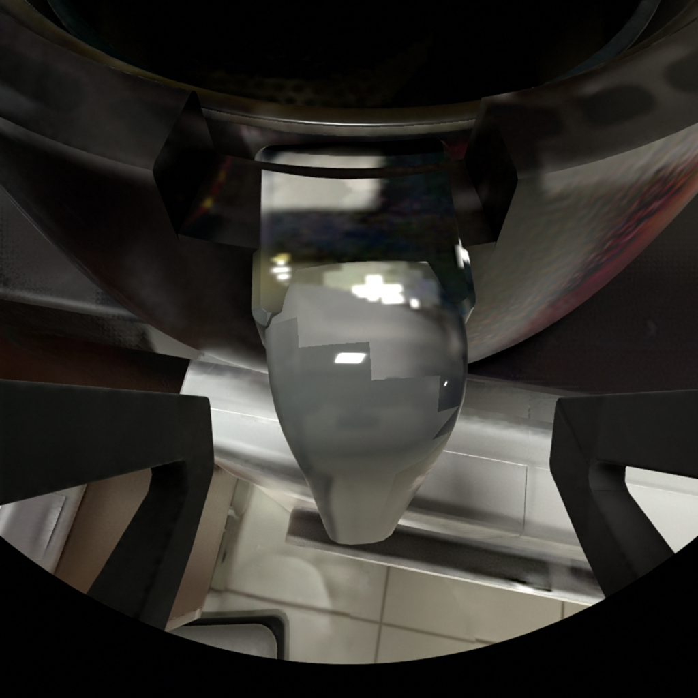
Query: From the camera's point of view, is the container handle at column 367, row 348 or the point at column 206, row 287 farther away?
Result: the point at column 206, row 287
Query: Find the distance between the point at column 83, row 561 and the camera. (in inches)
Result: roughly 16.7in
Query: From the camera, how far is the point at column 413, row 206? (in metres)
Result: roughly 0.106m
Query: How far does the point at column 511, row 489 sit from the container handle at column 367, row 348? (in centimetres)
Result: roughly 23.3cm
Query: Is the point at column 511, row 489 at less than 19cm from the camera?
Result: no
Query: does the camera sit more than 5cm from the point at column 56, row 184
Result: yes
